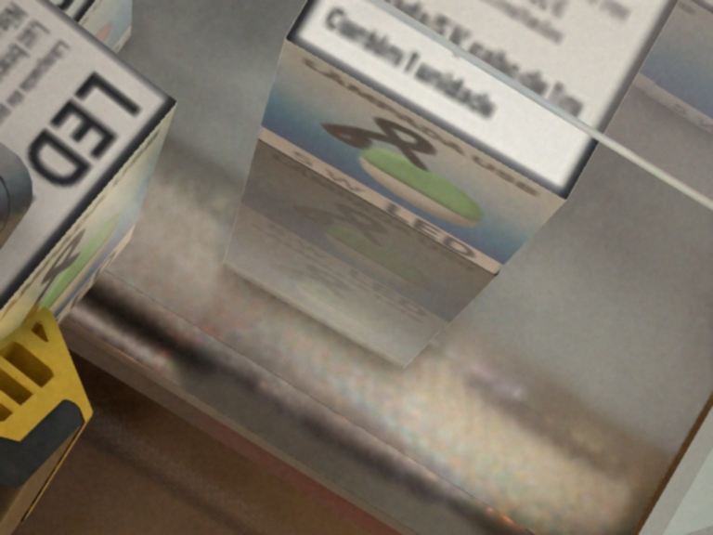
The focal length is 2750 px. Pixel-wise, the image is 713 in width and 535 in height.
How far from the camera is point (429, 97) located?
0.50 metres

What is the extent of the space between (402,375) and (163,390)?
0.276ft

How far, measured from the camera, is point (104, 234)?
1.794 feet

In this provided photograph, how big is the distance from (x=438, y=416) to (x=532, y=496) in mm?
35

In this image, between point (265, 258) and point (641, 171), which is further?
point (641, 171)

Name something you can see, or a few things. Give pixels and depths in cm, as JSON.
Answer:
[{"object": "led bulb box", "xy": [315, 226], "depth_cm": 64.9}]

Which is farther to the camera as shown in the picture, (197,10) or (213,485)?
(213,485)

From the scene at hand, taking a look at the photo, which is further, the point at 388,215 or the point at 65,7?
the point at 65,7

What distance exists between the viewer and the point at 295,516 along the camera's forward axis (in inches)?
34.14

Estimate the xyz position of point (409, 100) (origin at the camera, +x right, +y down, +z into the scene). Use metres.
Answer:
(0.010, -0.030, 0.500)

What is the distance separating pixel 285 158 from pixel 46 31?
0.337 feet

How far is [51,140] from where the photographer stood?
499mm

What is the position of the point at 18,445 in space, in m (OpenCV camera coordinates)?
(-0.061, 0.032, 0.492)

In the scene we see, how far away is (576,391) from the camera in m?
0.78

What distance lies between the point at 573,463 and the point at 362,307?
0.10 m

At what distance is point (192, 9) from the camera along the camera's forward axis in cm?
78.9

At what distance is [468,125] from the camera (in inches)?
19.71

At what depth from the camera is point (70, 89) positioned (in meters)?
0.50
